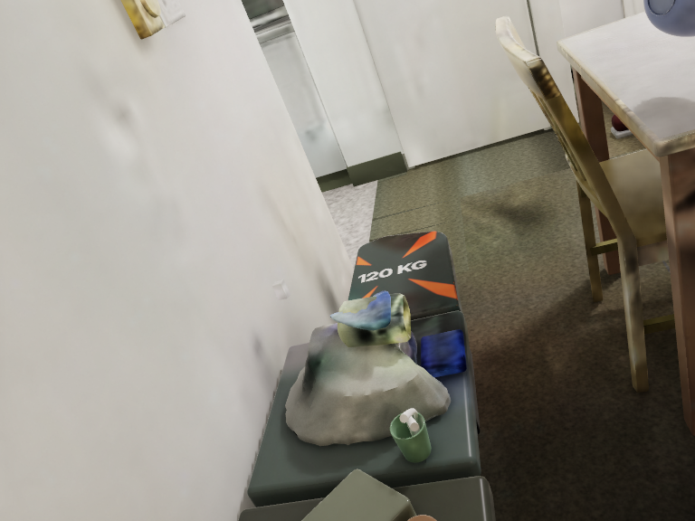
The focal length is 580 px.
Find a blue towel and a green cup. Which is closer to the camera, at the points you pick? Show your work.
Blue towel: pixel (447, 346), depth ≈ 114.9 cm
Green cup: pixel (401, 433), depth ≈ 98.5 cm
Comparison: 98.5 < 114.9
Answer: green cup
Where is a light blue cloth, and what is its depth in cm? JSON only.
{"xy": [376, 315], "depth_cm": 106.8}
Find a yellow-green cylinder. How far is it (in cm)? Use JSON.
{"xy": [402, 309], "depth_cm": 107.6}
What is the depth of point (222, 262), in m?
1.231
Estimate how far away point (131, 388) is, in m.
0.870
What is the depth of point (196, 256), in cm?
113.9
